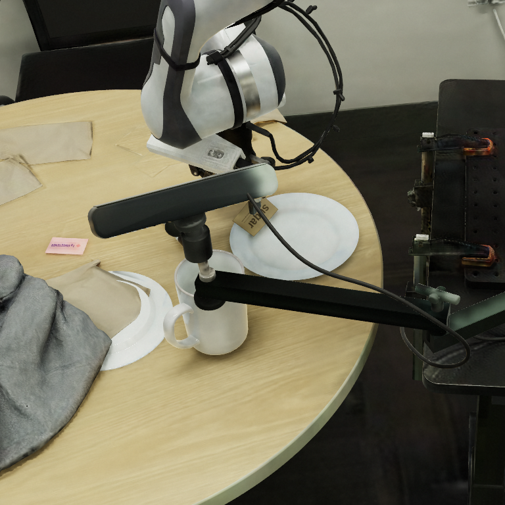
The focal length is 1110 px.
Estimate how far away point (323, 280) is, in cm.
158.0
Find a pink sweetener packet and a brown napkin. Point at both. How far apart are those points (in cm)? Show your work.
Pink sweetener packet: at (70, 242), depth ~ 165.0 cm
Brown napkin: at (58, 145), depth ~ 182.7 cm
Offset across the image ~ 17.2 cm
Depth offset = 182.7 - 165.0 = 17.7 cm
Straight-line distance = sqrt(offset across the image**2 + depth offset**2) = sqrt(17.2**2 + 17.7**2) = 24.7 cm
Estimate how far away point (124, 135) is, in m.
1.842
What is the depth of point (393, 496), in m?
2.166
